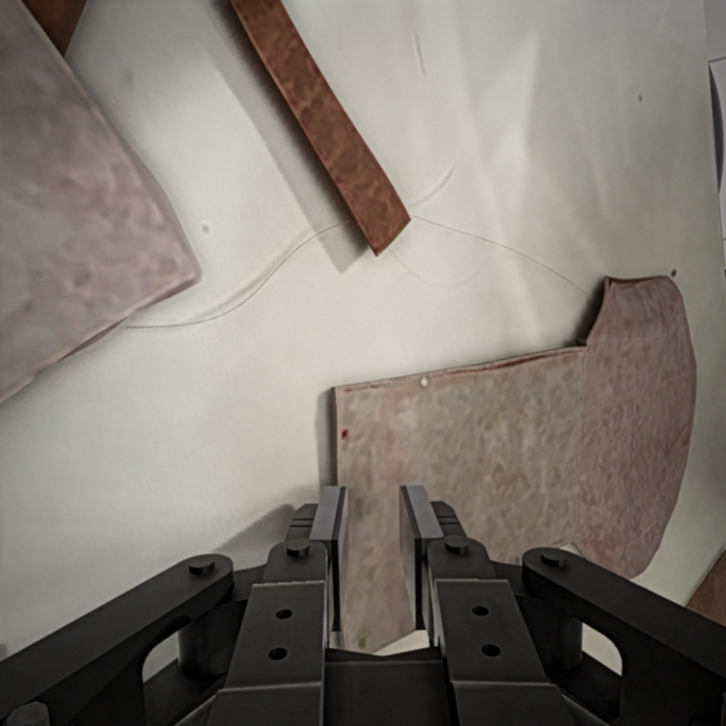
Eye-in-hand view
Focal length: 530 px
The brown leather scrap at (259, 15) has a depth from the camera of 131 mm.
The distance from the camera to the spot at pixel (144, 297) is 125 mm.
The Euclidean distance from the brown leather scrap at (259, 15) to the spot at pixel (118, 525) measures 130 mm.
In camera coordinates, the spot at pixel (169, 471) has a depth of 135 mm.
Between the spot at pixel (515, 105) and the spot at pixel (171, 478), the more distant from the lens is the spot at pixel (515, 105).
